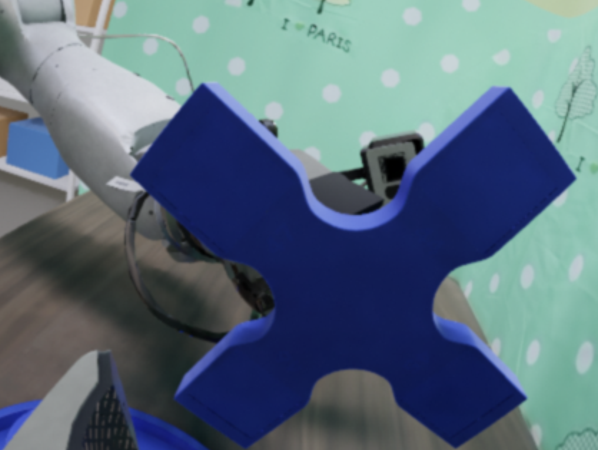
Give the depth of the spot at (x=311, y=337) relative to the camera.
113 millimetres.
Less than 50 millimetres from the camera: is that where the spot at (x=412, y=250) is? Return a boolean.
False
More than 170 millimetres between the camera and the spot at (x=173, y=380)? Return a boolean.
True
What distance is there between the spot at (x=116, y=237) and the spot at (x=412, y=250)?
469 millimetres.
